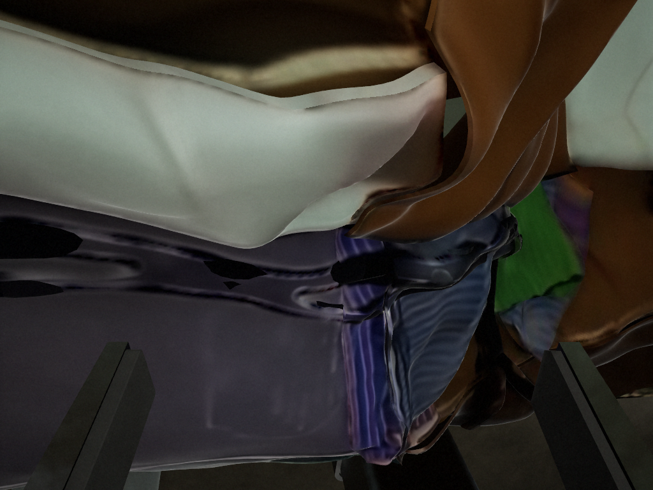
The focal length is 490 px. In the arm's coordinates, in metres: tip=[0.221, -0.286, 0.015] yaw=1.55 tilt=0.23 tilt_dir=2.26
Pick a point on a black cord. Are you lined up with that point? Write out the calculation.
Black cord: at (488, 327)
Spot straight below the gripper: (295, 213)
Error right in the picture ≈ 0.150 m
Error up in the picture ≈ -0.148 m
Picture right, in the arm's axes = (cos(yaw), sin(yaw)) = (cos(1.55), sin(1.55)) = (0.021, 1.000)
Picture up, in the arm's axes = (-sin(yaw), cos(yaw)) = (-1.000, 0.021)
Move = error right × picture right + error up × picture up = 0.150 × (0.021, 1.000) + (-0.148) × (-1.000, 0.021) = (0.151, 0.147) m
Goal = tip + move = (0.221, -0.286) + (0.151, 0.147) = (0.372, -0.139) m
Length of the move = √(0.151² + 0.147²) = 0.211 m
Lined up (within 0.02 m)? 0.211 ≥ 0.02, so no
